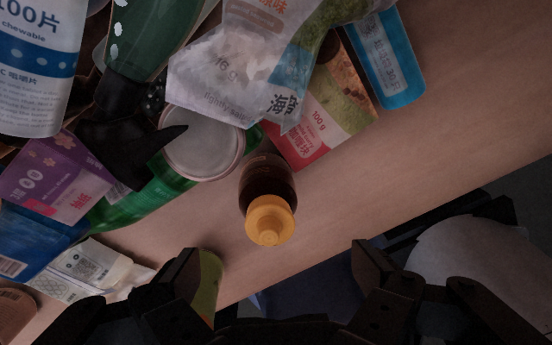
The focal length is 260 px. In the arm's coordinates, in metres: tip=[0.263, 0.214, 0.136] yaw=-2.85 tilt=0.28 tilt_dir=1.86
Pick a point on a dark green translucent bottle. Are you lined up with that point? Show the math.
Dark green translucent bottle: at (132, 60)
Going straight down, the gripper lands at: (273, 206)
Error right in the image ≈ -0.093 m
Error up in the image ≈ 0.105 m
Image right, in the arm's axes = (cos(yaw), sin(yaw)) = (cos(-2.85), sin(-2.85)) = (-0.958, -0.287)
Image up, in the arm's axes = (-sin(yaw), cos(yaw)) = (0.287, -0.958)
Move = error right * image right + error up * image up = -0.093 * (-0.958, -0.287) + 0.105 * (0.287, -0.958) = (0.119, -0.074) m
New position = tip + move = (0.263, 0.214) + (0.119, -0.074) = (0.382, 0.140) m
Distance to move = sqrt(0.119^2 + (-0.074)^2) = 0.140 m
Lined up (within 0.02 m)? 0.140 >= 0.02, so no
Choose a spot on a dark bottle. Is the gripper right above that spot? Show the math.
Dark bottle: at (280, 183)
Going straight down, the gripper lands at: (273, 206)
Error right in the image ≈ 0.007 m
Error up in the image ≈ 0.003 m
Image right, in the arm's axes = (cos(yaw), sin(yaw)) = (cos(-2.85), sin(-2.85)) = (-0.958, -0.287)
Image up, in the arm's axes = (-sin(yaw), cos(yaw)) = (0.287, -0.958)
Move = error right * image right + error up * image up = 0.007 * (-0.958, -0.287) + 0.003 * (0.287, -0.958) = (-0.006, -0.005) m
New position = tip + move = (0.263, 0.214) + (-0.006, -0.005) = (0.257, 0.209) m
Distance to move = sqrt((-0.006)^2 + (-0.005)^2) = 0.008 m
Lined up (within 0.02 m)? 0.008 < 0.02, so yes
